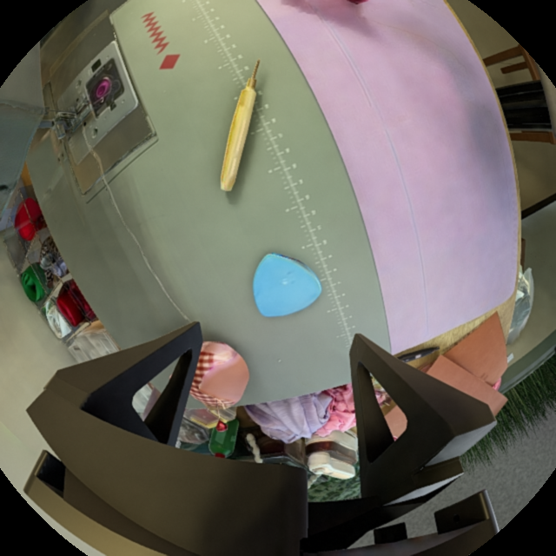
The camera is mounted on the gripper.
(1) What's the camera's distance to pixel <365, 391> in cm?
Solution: 9.1 cm
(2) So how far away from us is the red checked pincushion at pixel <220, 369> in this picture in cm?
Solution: 16.4 cm
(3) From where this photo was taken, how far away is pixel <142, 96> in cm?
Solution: 10.2 cm
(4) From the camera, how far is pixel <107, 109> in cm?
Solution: 10.3 cm
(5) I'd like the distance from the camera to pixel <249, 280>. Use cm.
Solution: 15.5 cm
